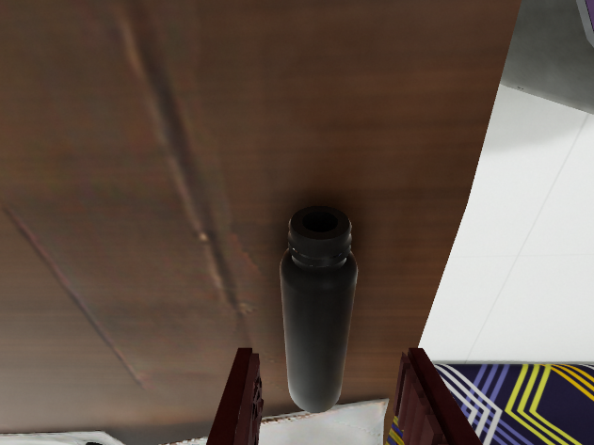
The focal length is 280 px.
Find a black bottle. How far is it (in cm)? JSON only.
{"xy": [318, 253], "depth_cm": 7.1}
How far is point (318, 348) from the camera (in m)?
0.089
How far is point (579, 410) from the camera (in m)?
0.716
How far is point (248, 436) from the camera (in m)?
0.059
